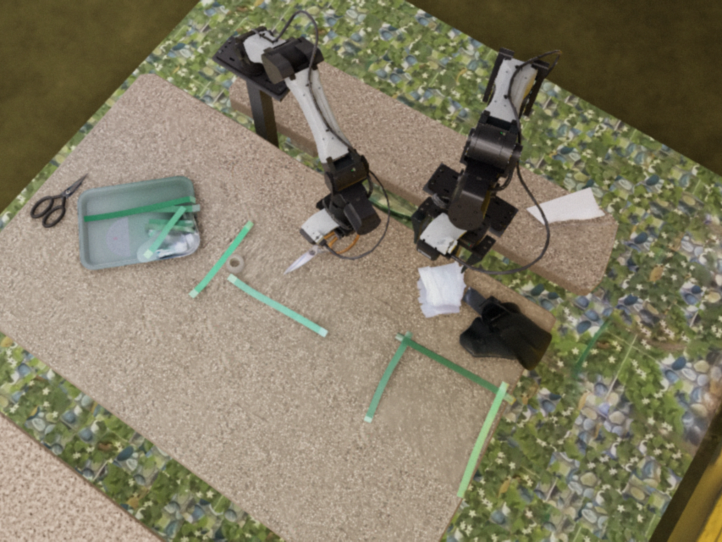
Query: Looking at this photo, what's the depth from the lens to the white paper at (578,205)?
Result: 6.8 ft
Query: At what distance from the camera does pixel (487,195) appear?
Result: 4.0 ft
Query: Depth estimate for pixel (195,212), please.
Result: 5.9 ft
